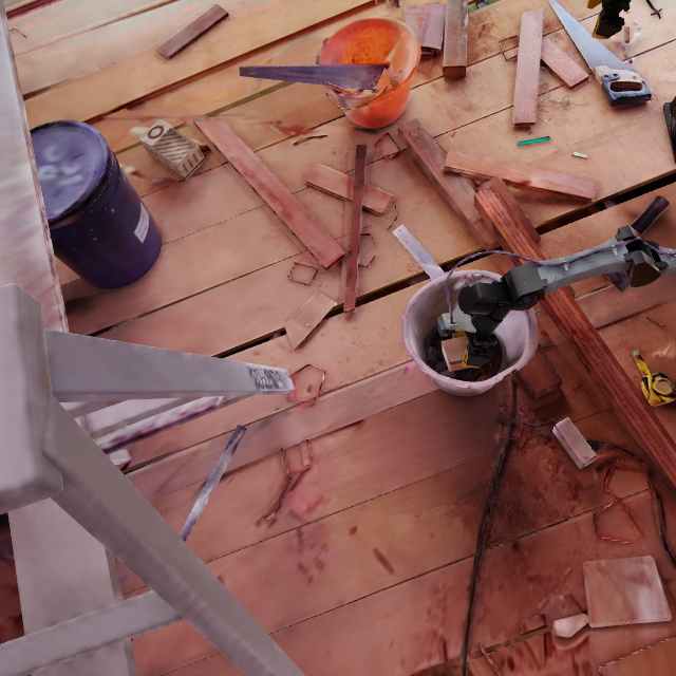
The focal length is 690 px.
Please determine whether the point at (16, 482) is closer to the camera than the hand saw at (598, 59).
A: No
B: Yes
B
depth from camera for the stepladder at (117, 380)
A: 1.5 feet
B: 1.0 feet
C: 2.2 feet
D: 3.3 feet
C
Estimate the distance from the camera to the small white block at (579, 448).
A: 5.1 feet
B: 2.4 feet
A
